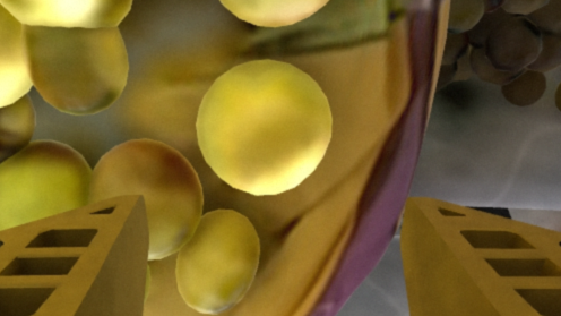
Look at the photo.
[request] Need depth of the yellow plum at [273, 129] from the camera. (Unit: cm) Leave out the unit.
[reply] 15.5
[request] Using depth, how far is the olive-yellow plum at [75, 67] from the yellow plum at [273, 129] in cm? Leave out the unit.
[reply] 5.3
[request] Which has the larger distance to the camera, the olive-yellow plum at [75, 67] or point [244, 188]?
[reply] point [244, 188]
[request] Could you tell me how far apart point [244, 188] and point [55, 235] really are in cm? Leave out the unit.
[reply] 6.6
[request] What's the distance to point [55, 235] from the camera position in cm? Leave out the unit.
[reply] 10.9
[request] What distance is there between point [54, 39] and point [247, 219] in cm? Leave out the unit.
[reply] 10.4
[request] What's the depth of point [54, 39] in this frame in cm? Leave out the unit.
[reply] 12.8
